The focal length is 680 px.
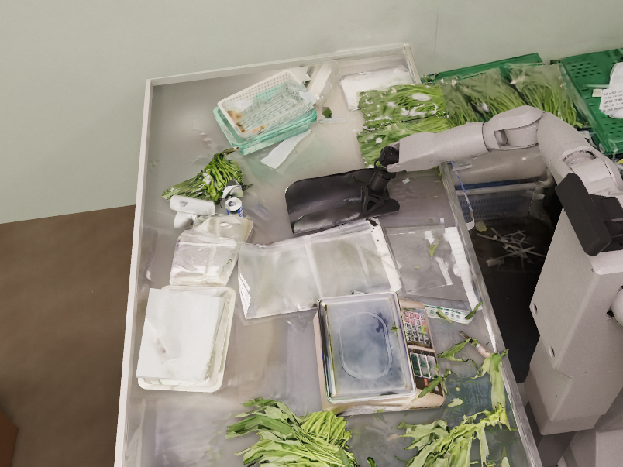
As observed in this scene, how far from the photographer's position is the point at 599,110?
2.88 meters

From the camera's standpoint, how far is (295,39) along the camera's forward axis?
2.85 meters

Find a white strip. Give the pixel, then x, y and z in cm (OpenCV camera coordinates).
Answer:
(465, 278), at (49.7, 14.5, 223.4)

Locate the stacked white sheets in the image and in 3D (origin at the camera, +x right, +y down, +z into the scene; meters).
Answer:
(187, 322), at (-0.383, 0.274, 2.090)

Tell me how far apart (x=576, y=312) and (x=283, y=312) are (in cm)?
97.6

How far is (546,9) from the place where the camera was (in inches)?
114.31

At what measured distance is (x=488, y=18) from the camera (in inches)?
114.24

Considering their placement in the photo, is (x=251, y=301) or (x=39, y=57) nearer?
(x=251, y=301)

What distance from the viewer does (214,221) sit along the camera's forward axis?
7.789 feet

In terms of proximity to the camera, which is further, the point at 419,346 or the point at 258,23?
the point at 258,23

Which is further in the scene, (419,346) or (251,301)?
(251,301)

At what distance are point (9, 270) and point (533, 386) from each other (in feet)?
8.27

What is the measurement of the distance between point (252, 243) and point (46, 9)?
125.2cm

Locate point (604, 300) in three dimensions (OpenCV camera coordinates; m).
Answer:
(0.600, 0.138, 1.429)

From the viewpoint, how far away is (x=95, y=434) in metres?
2.79

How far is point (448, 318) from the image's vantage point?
2.14 meters

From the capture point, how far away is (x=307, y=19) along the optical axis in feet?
9.13

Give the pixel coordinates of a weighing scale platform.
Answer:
(376,357)

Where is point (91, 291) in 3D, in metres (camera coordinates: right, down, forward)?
(-1.055, 0.278, 3.227)

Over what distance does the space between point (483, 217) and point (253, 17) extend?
4.612 ft
